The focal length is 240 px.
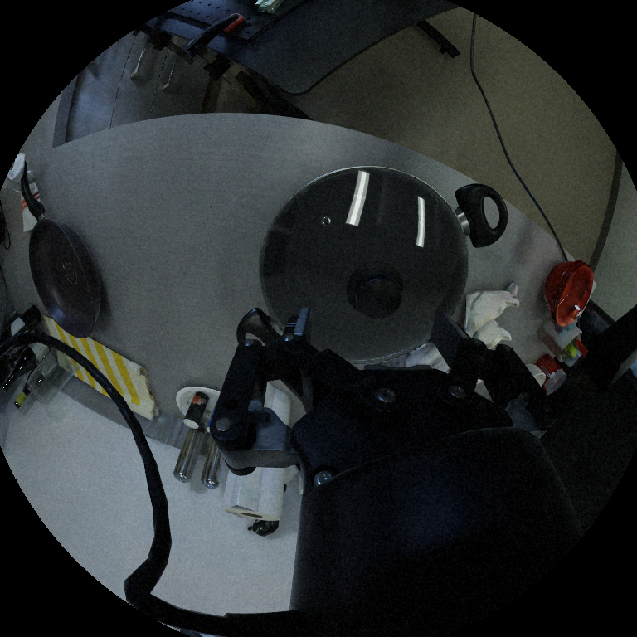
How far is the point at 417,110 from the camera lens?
81.3 centimetres

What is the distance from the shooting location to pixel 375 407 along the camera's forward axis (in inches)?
2.55

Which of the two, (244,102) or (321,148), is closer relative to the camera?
(321,148)

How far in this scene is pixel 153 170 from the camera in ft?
0.859

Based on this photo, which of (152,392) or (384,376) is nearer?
(384,376)

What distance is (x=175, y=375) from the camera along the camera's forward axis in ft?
1.672

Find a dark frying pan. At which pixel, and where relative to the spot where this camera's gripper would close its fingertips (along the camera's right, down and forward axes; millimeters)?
(72, 286), offset (-663, -78, 194)

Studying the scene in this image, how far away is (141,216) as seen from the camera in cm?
30.2

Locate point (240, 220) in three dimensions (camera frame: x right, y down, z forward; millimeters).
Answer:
(-117, -147, 320)

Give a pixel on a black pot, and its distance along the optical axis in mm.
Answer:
(472,202), 201 mm

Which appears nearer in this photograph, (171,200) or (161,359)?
(171,200)

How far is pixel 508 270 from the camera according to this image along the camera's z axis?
13.81 inches

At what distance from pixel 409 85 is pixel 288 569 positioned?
77.02 inches

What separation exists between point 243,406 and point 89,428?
0.901 metres

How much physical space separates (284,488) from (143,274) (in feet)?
1.884

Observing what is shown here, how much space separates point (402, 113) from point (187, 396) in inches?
59.58

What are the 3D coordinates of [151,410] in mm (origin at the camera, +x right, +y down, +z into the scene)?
(-530, 293, 579)

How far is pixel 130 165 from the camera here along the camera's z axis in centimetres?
24.9

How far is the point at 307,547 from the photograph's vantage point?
3.2 centimetres
